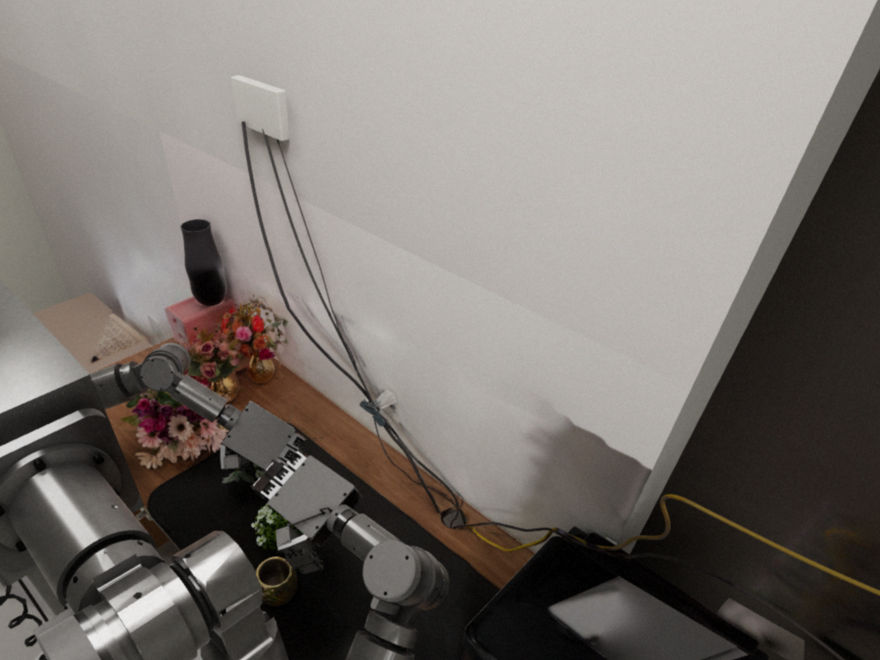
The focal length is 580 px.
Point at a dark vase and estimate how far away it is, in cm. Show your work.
Location: (205, 285)
Opposite edges: (192, 219), (214, 305)
Apparent size = sqrt((214 - 192)^2 + (305 - 219)^2) = 89 px
True size ≈ 22.6 cm
Depth = focal length * true size / apparent size = 580 * 22.6 / 89 = 147.3 cm
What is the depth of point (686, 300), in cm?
70.4
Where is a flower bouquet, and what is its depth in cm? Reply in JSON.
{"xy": [214, 359], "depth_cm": 134.4}
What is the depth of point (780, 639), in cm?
82.9
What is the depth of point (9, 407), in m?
0.58
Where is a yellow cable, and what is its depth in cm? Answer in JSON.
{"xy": [668, 523], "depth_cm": 87.9}
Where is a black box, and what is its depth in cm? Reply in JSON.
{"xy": [562, 652], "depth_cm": 83.5}
